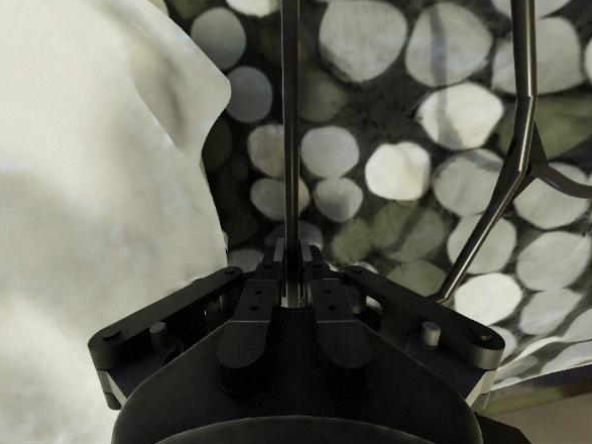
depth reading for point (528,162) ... 5.0 inches
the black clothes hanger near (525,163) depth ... 4.9 inches
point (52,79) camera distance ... 5.1 inches
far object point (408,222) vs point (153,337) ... point (408,222)
